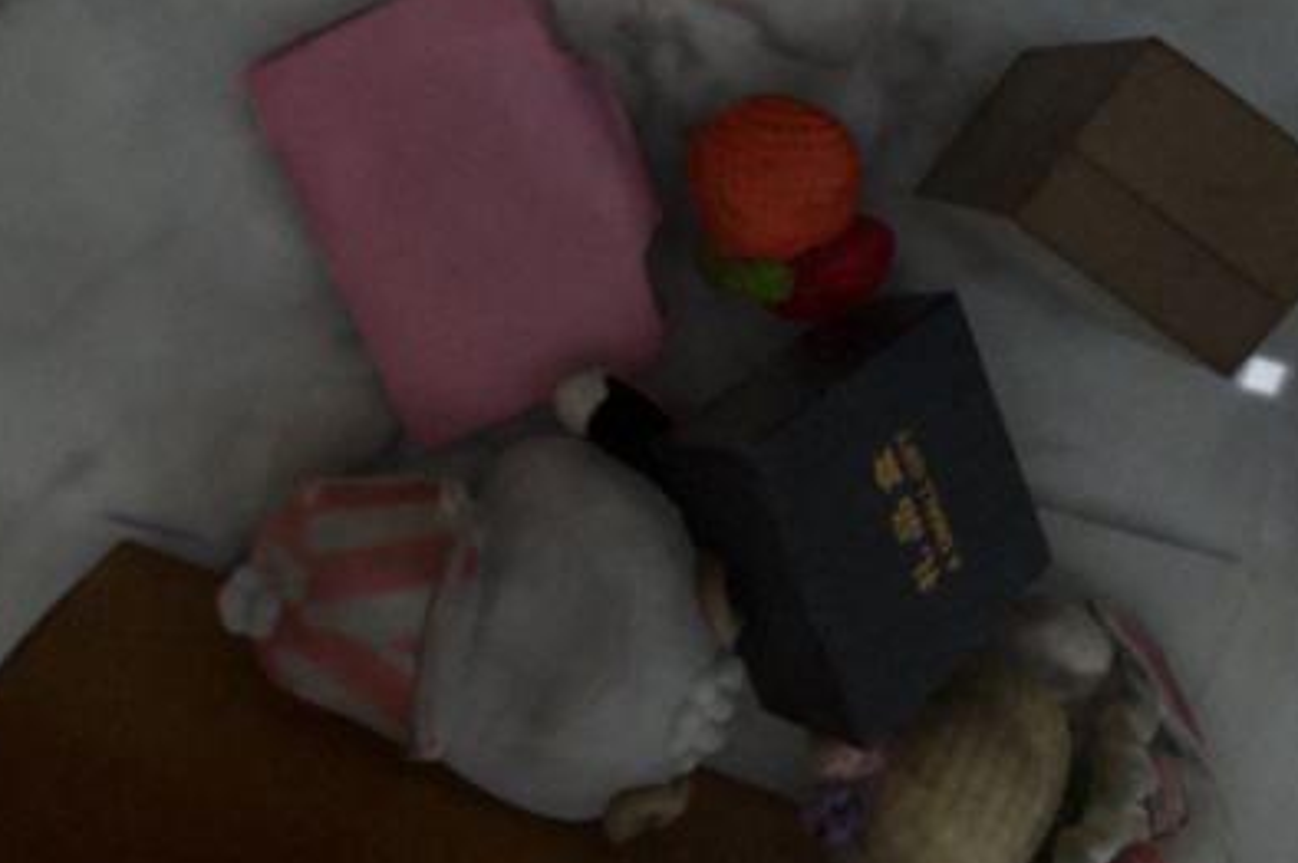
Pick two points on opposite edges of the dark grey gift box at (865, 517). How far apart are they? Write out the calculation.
True size ≈ 8.2 cm
Endpoints: (789, 339), (938, 685)
Size in the image = sqrt((938 - 789)^2 + (685 - 339)^2) = 377 px
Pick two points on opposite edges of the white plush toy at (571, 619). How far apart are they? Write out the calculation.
True size ≈ 8.9 cm
Endpoints: (342, 714), (717, 559)
Size in the image = sqrt((717 - 342)^2 + (714 - 559)^2) = 406 px
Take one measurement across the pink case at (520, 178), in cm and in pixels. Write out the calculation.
True size ≈ 7.8 cm
Endpoints: (326, 266), (632, 128)
Size in the image = sqrt((632 - 326)^2 + (266 - 128)^2) = 336 px
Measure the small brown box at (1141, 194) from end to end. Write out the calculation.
True size ≈ 7.8 cm
Endpoints: (995, 85), (1291, 306)
Size in the image = sqrt((1291 - 995)^2 + (306 - 85)^2) = 369 px
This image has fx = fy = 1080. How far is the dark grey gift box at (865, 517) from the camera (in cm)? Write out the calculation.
Distance from the camera = focal length * true size / size in the image = 1080 * 8.2 / 377 = 23.5 cm
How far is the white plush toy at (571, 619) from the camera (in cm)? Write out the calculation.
Distance from the camera = focal length * true size / size in the image = 1080 * 8.9 / 406 = 23.7 cm
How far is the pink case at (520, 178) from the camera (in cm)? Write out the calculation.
Distance from the camera = focal length * true size / size in the image = 1080 * 7.8 / 336 = 25.1 cm
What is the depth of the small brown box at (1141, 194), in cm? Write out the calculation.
Distance from the camera = focal length * true size / size in the image = 1080 * 7.8 / 369 = 22.8 cm
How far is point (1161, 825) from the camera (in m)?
0.234
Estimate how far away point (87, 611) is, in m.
0.251
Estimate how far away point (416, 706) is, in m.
0.228
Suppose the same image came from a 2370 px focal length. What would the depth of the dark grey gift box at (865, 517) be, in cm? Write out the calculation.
Distance from the camera = focal length * true size / size in the image = 2370 * 8.2 / 377 = 51.5 cm
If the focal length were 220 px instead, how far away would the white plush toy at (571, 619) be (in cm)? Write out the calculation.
Distance from the camera = focal length * true size / size in the image = 220 * 8.9 / 406 = 4.8 cm
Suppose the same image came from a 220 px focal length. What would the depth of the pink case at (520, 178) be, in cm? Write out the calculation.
Distance from the camera = focal length * true size / size in the image = 220 * 7.8 / 336 = 5.1 cm
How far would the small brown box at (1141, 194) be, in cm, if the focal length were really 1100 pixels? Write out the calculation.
Distance from the camera = focal length * true size / size in the image = 1100 * 7.8 / 369 = 23.3 cm
